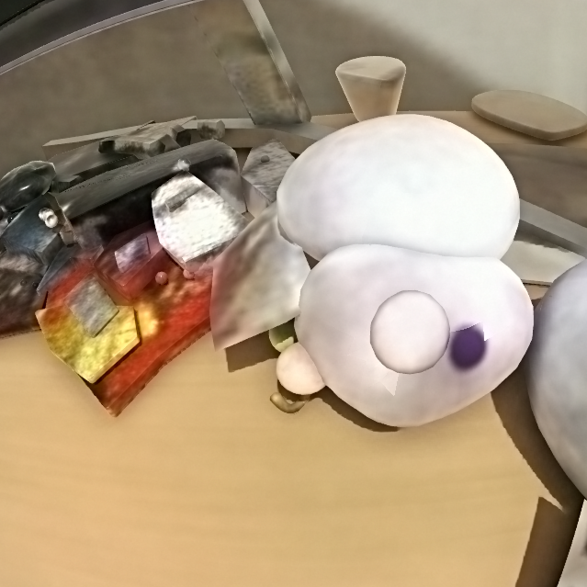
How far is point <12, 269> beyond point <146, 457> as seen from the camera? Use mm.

Just about 65 mm.

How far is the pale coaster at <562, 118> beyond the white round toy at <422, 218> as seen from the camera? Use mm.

Just about 166 mm.

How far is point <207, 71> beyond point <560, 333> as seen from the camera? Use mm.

Just about 288 mm.

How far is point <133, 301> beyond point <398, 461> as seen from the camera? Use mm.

Just about 48 mm.

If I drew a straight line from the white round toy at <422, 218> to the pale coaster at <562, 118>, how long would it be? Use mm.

approx 262 mm

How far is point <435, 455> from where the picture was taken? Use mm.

85 mm or so.

